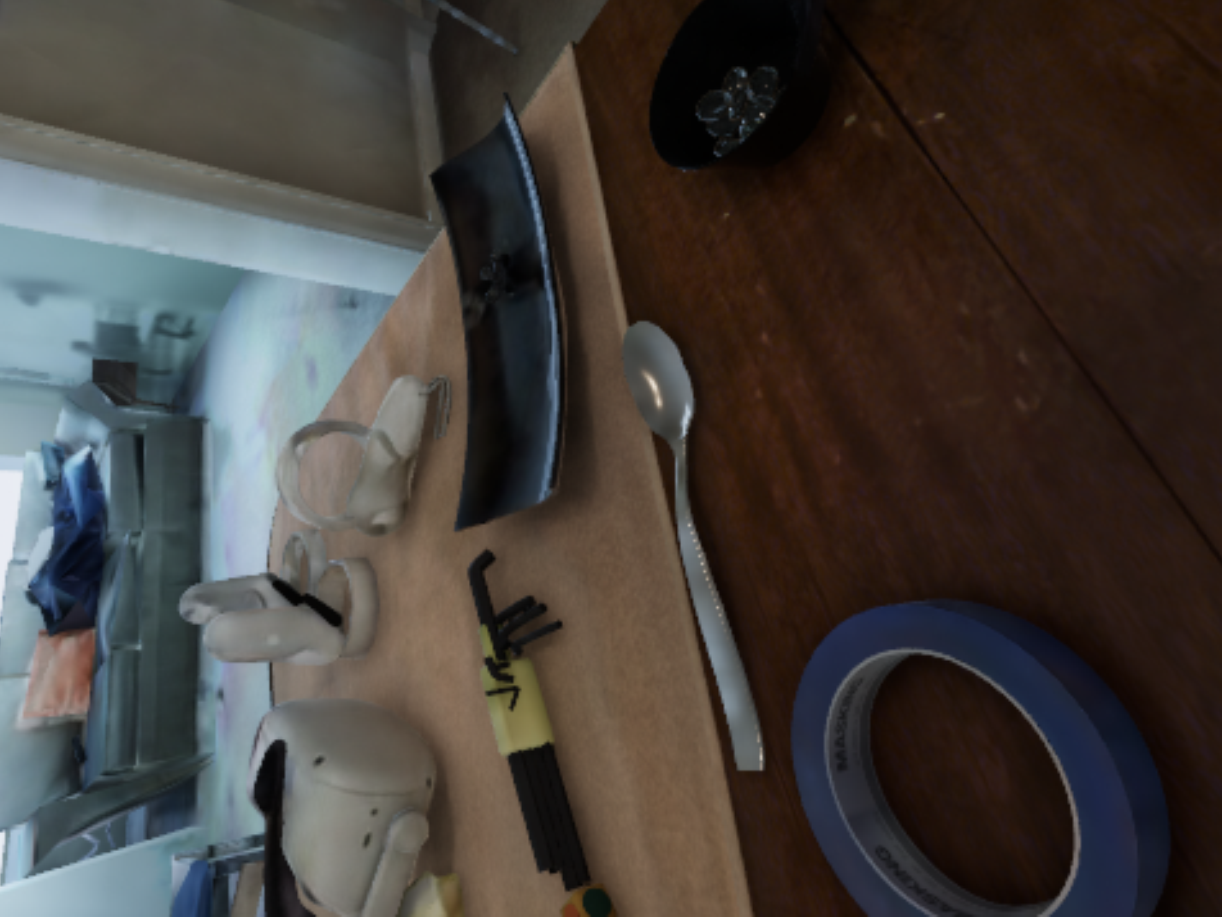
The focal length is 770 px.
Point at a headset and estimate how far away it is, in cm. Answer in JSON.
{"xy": [376, 789], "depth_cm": 48.6}
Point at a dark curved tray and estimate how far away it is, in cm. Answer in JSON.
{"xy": [504, 425], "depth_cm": 48.0}
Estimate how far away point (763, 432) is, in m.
0.346
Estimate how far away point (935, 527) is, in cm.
27.9
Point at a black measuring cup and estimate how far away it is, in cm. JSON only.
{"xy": [694, 65], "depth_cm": 37.6}
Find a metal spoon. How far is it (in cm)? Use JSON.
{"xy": [658, 355], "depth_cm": 39.5}
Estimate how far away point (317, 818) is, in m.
0.485
